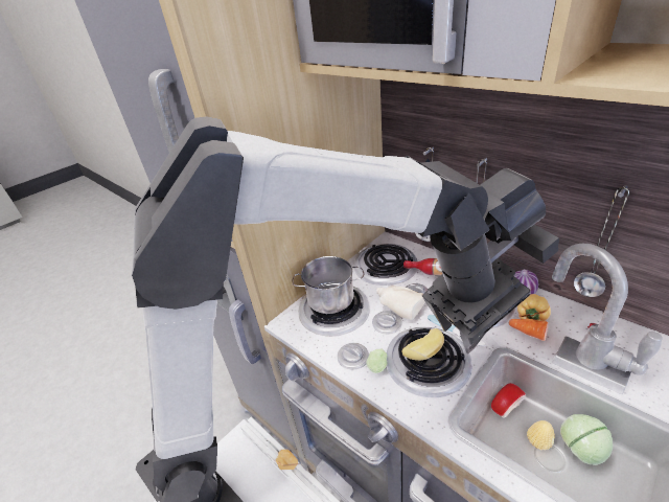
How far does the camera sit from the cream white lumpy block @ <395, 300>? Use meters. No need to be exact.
0.71m
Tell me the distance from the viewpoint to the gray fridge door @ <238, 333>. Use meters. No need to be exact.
0.78m
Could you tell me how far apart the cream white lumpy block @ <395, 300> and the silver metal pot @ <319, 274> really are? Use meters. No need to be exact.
0.16m
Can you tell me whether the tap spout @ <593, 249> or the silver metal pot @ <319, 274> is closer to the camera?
the tap spout
